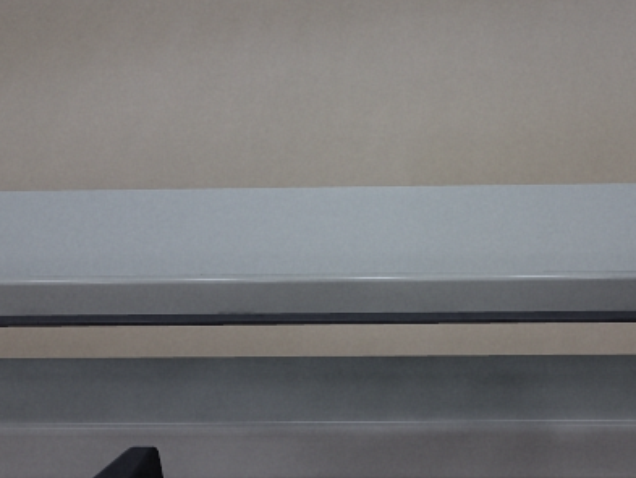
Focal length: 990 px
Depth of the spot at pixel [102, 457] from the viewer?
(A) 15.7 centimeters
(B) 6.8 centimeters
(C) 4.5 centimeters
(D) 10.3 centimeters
A

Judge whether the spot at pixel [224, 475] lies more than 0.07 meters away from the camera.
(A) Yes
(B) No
A

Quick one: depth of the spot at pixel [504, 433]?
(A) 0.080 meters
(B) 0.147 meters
B

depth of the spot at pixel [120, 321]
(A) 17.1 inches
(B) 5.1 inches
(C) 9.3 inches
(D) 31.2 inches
B

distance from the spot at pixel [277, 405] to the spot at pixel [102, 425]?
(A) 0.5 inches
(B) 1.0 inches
B

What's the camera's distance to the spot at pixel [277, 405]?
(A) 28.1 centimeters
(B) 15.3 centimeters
B

